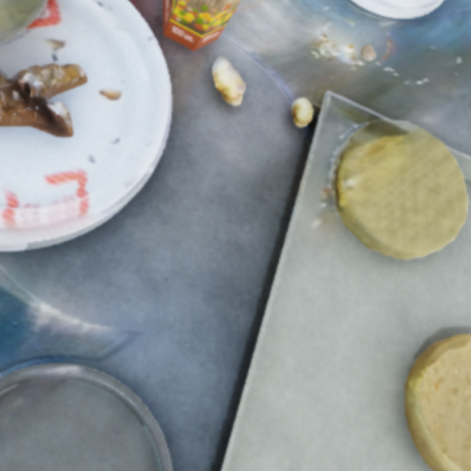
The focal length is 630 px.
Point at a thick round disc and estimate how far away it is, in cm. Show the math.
Location: (404, 173)
Edges: (363, 127), (433, 252)
Apparent span = √((433 - 363)² + (252 - 127)²) = 143 px
Physical span ≈ 7.9 cm
Depth = focal length × physical span / apparent span = 630 × 7.9 / 143 = 34.8 cm
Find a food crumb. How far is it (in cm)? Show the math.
Location: (224, 79)
Edges: (215, 62), (241, 101)
Apparent span = √((241 - 215)² + (101 - 62)²) = 47 px
Physical span ≈ 2.6 cm
Depth = focal length × physical span / apparent span = 630 × 2.6 / 47 = 34.9 cm
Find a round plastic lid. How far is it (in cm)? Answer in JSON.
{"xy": [89, 449], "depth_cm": 28.0}
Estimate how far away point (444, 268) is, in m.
0.355
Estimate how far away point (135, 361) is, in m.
0.300
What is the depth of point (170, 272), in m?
0.317
